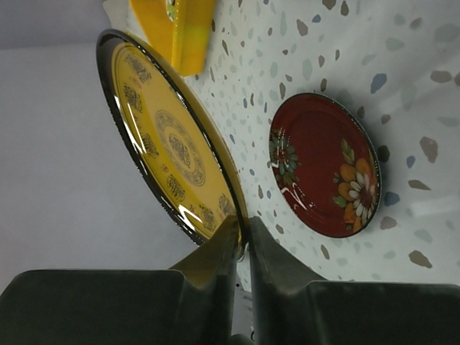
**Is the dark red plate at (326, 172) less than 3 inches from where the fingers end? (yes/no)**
no

